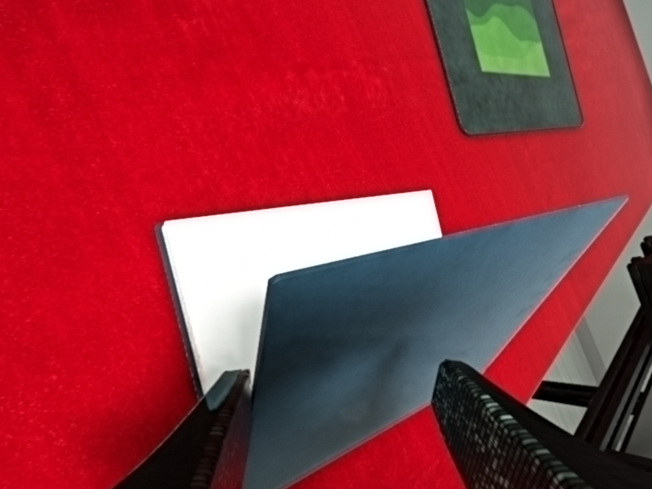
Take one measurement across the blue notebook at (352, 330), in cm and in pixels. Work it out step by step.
True size ≈ 21.9 cm
Edge pixels: (191, 371), (563, 277)
Size in the image = sqrt((563 - 191)^2 + (371 - 277)^2) = 384 px
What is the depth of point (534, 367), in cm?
34.7
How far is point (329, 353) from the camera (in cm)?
11.1
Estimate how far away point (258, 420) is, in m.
0.115
